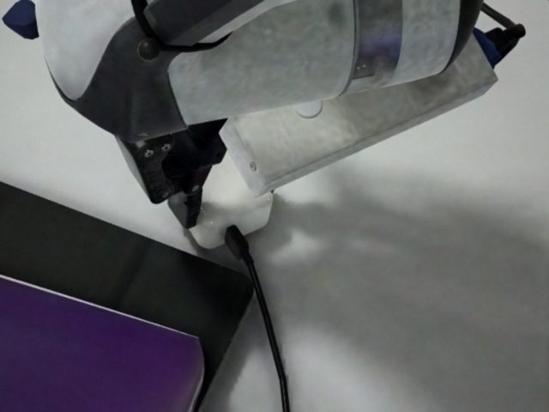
Query: The point at (x=545, y=86) — depth?
Result: 44.8 inches
Query: More than 20 inches between the camera and the black cable at pixel (x=286, y=403)?
Result: yep
Query: i need the depth for the point at (x=208, y=275)
Result: 40.1 inches
Query: How far away does the point at (x=489, y=218) sit from the point where this was shot?
Result: 42.4 inches
Query: What's the spatial distance between the black cable at pixel (x=286, y=403) and the point at (x=545, y=86)?
Result: 11.0 inches
Query: Does the point at (x=431, y=389) lie beyond 20 inches of the camera?
Result: yep
Query: Estimate the camera's range to the point at (x=64, y=156).
Result: 42.3 inches
Query: Let me know the depth of the point at (x=135, y=27).
Result: 26.6 inches
